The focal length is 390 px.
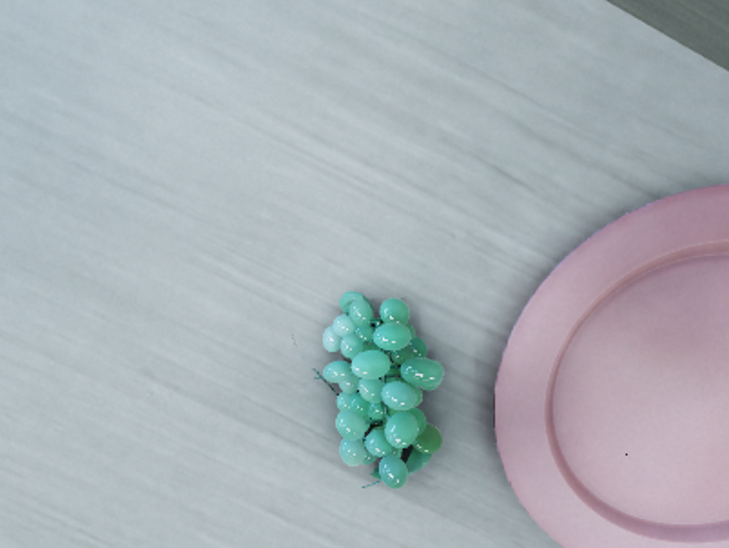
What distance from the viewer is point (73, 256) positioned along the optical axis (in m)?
0.235

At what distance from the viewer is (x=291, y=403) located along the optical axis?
24.8cm

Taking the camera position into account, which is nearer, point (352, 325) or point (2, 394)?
point (352, 325)

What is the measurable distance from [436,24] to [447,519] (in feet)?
1.002

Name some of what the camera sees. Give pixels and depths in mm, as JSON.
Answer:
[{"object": "pink plate", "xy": [713, 334], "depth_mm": 236}]

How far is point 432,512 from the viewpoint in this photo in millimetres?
258

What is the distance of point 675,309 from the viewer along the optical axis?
235 mm

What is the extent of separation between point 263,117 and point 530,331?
0.197 m

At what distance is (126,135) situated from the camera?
22.7 centimetres

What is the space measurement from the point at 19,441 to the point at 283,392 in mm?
192

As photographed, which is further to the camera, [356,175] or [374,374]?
[356,175]

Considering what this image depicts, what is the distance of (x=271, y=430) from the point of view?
0.250 metres

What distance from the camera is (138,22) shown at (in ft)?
0.723

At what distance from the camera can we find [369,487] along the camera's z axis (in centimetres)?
25.6

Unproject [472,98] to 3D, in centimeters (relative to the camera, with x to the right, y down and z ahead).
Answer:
(5.9, -9.6, 22.7)

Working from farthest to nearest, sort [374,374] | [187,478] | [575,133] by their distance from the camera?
[187,478], [575,133], [374,374]

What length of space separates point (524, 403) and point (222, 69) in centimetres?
26.2

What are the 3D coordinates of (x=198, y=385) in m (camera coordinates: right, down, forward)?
(-0.111, 0.074, 0.246)
